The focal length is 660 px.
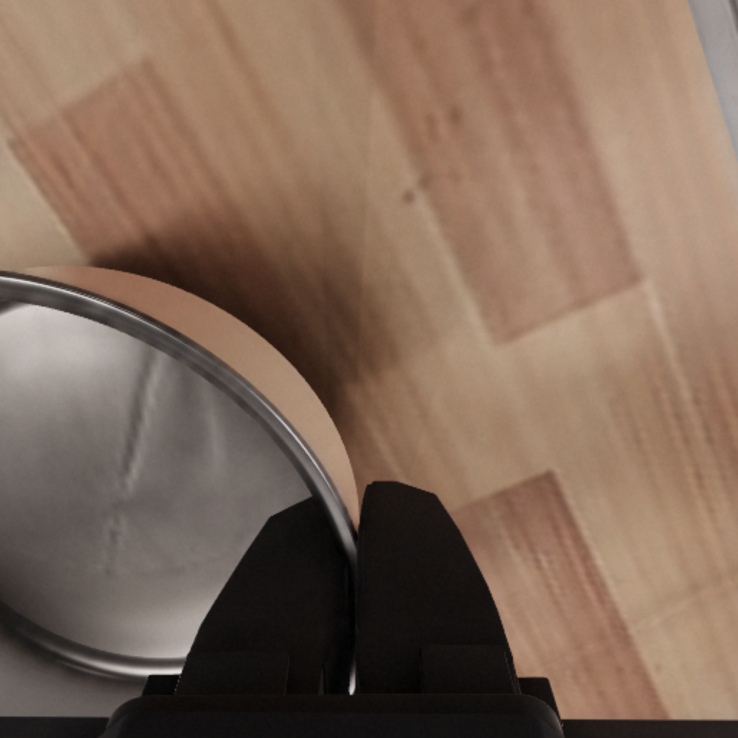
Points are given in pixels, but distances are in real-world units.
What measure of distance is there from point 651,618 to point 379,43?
0.138 metres

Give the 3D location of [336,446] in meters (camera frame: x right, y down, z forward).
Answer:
(-0.005, 0.013, 0.109)

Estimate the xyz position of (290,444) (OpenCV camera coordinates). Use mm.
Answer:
(-10, 10, 85)

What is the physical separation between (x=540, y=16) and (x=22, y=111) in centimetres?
8.8

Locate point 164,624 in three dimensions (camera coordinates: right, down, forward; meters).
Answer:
(-0.042, 0.052, 0.135)

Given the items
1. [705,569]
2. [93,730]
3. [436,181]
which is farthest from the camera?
[705,569]

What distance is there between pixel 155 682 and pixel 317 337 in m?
0.071

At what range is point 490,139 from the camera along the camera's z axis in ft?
0.377

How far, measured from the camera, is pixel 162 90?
11.3 cm

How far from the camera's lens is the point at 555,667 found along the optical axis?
0.538ft

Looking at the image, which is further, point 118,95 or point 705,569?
point 705,569

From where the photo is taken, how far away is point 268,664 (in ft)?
0.236

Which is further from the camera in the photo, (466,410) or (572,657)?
(572,657)

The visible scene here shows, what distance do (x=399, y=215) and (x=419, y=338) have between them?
0.024 meters

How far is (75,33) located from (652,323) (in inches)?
4.47

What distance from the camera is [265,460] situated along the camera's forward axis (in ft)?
0.388

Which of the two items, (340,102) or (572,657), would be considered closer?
(340,102)

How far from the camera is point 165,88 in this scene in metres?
0.113

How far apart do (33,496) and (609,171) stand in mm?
121

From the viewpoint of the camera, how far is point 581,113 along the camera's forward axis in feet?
0.371

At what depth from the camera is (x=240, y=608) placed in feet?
0.268

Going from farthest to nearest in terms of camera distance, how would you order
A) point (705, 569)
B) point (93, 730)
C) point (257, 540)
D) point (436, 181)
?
point (705, 569), point (436, 181), point (257, 540), point (93, 730)

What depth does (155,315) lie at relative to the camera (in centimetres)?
9.0
